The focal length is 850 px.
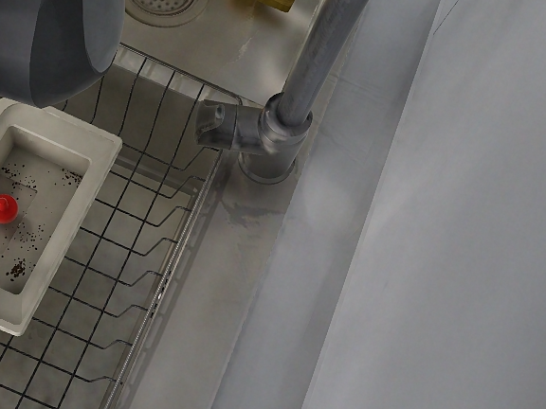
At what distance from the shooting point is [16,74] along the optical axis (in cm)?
40.8

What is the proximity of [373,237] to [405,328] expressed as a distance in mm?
205

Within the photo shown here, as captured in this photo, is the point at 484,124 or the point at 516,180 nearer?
the point at 516,180

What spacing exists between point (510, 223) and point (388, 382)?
13.4 centimetres

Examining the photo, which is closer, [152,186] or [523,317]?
[523,317]

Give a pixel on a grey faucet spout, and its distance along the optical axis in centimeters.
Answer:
(330, 15), 51.8 centimeters

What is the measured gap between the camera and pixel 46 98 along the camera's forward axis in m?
0.429

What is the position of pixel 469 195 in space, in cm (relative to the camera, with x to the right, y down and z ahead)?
(11.1, -0.5, 47.8)

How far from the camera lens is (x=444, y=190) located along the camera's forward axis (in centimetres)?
53.7

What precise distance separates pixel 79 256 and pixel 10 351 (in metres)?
0.112

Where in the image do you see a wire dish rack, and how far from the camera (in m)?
(114, 390), 0.642 m

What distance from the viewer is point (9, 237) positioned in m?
0.699

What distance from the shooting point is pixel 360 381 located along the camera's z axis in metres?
0.542

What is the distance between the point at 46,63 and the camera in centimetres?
40.6

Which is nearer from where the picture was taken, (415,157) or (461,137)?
(461,137)

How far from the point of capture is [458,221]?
47.9 centimetres

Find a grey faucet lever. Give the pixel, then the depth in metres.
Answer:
[210,114], 0.626 metres

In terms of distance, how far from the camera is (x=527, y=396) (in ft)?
0.997

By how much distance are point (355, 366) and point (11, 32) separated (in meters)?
0.313

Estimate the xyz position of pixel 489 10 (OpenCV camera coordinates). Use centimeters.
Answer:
(16.0, -14.3, 62.4)
